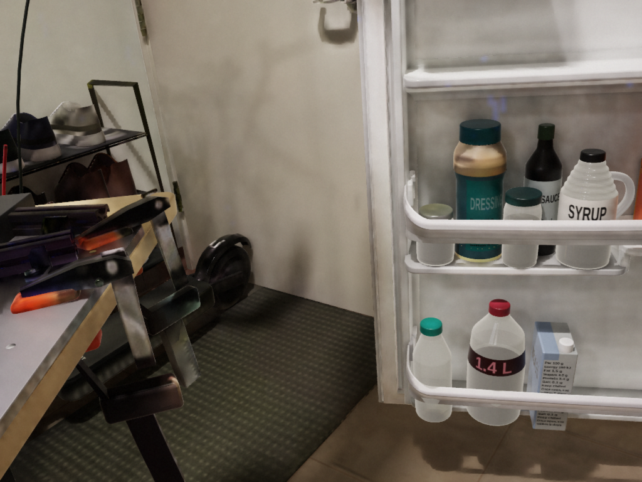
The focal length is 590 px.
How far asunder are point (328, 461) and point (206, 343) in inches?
24.82

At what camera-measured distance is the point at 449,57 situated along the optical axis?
3.291ft

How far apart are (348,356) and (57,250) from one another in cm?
120.6

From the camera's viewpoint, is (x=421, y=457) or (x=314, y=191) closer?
(x=421, y=457)

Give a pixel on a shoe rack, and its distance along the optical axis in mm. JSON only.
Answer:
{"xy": [110, 137], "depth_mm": 1712}

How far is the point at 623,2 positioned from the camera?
3.023 feet

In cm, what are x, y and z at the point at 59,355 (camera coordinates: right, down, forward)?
(-19.1, 8.4, 43.2)

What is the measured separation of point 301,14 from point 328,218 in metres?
0.590

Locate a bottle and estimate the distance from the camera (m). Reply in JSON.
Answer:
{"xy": [426, 352], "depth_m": 1.100}

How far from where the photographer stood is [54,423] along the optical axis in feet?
5.070

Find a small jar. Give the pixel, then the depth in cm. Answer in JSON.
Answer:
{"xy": [440, 257], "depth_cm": 104.0}

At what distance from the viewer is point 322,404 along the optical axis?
1499mm

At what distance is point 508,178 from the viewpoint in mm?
1072

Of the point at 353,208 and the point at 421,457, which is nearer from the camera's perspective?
the point at 421,457

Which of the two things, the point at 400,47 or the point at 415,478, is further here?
the point at 415,478

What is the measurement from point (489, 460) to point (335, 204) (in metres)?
0.831

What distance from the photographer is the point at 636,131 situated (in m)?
0.997

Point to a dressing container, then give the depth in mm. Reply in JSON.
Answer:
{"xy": [475, 189], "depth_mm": 1000}

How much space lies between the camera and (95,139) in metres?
1.627

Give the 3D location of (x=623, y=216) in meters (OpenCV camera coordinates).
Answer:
(0.542, -0.044, 1.059)

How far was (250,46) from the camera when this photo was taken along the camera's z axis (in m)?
1.732
